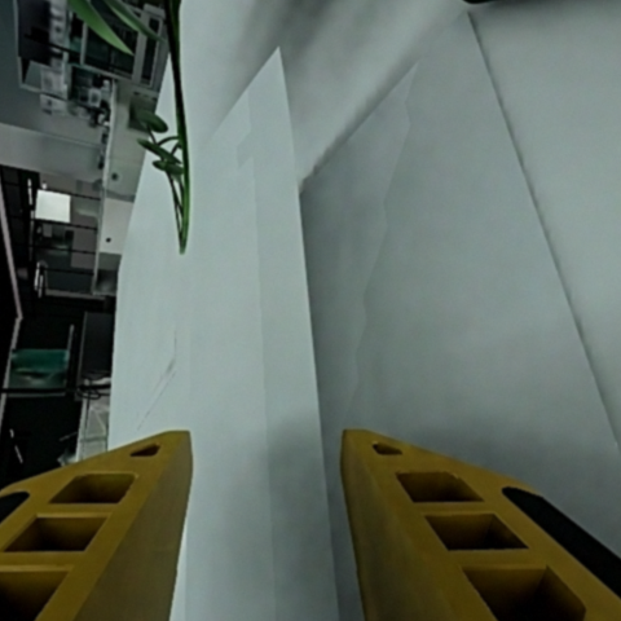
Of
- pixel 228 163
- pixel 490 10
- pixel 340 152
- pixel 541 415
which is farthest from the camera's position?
pixel 340 152

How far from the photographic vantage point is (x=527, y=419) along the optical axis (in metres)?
0.106

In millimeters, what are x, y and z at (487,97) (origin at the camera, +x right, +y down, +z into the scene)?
(51, -63, 121)

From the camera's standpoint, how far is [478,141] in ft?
0.402

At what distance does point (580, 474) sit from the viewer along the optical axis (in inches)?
3.75

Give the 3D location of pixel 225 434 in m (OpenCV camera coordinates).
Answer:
(-0.027, 0.038, 0.125)

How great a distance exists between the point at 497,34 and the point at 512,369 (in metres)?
0.098

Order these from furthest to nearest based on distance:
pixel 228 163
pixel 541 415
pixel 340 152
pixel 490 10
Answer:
pixel 340 152, pixel 228 163, pixel 490 10, pixel 541 415

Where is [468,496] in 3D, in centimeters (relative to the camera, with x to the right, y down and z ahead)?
(2.6, 3.1, 7.2)

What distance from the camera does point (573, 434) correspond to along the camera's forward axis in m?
0.097

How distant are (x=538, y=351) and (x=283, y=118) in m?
0.099

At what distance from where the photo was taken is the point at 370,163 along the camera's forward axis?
166 millimetres

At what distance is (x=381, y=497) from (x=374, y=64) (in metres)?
0.171

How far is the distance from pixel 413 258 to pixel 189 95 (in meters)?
0.502

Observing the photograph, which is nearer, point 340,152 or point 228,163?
point 228,163

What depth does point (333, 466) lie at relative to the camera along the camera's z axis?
17.2 cm

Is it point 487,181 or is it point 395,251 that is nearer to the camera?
point 487,181

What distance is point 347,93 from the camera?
0.187m

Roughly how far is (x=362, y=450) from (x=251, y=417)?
41mm

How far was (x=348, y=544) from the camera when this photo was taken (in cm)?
16.0

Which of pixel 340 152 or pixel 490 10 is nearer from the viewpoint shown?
pixel 490 10

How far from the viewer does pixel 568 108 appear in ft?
0.338

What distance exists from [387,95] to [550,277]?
10.3 centimetres
